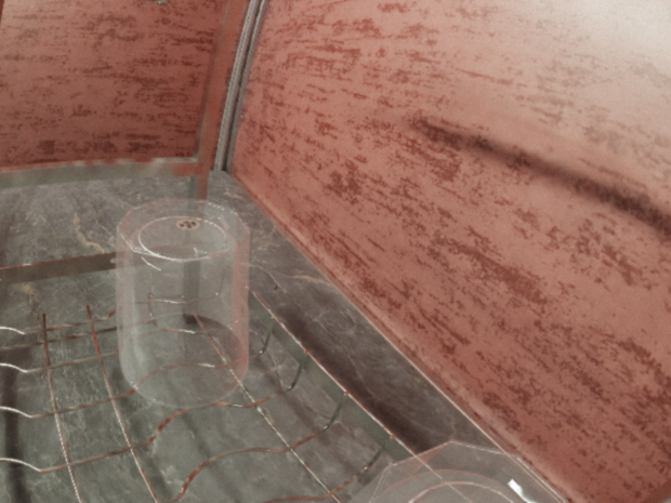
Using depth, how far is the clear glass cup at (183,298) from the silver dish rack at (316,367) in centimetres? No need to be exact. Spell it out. Eight centimetres.
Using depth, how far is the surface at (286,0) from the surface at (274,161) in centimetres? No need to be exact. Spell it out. Thirty-three centimetres.
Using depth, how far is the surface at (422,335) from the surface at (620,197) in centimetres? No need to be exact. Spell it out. Twenty-four centimetres.
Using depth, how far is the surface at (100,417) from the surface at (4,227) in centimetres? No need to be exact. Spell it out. Thirty-four centimetres.
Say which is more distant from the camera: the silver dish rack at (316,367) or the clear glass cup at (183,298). The silver dish rack.
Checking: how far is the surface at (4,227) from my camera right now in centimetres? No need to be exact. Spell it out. Thirty-one centimetres.
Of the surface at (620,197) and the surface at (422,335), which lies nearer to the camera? The surface at (620,197).
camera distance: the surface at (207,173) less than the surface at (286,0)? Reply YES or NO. YES.
